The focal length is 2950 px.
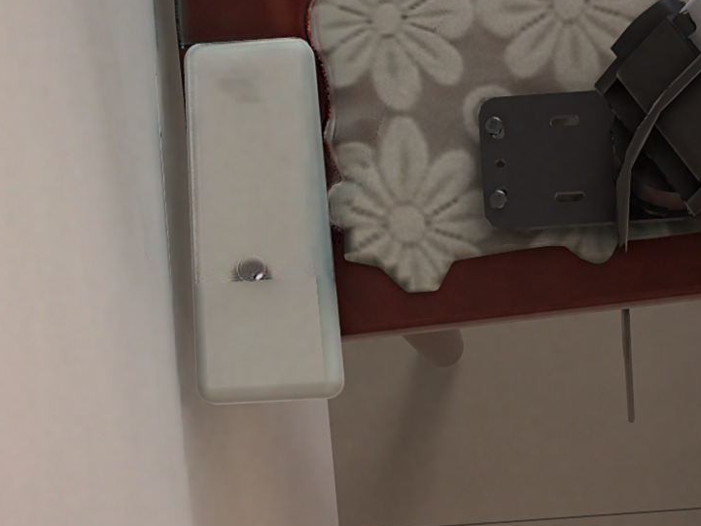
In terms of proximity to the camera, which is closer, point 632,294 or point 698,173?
point 698,173

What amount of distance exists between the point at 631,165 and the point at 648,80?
63mm

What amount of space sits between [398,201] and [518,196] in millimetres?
68

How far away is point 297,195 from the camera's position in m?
1.543

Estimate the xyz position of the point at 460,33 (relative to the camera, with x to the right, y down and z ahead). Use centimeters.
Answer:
(5.9, -12.2, 157.2)

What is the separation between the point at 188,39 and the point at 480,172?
0.174 m

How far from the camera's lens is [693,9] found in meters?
1.380

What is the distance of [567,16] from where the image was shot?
5.143ft

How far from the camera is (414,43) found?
5.163ft

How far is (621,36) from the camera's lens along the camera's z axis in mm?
1434

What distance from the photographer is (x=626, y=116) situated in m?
1.462

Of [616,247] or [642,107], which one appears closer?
[642,107]

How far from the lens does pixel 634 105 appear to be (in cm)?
146.2

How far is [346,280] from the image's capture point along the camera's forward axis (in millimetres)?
1561

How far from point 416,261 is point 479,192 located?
0.049 metres

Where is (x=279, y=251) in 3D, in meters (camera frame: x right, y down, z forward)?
(-0.037, -0.006, 1.541)

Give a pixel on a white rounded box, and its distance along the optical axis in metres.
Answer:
(271,309), 1.537 metres
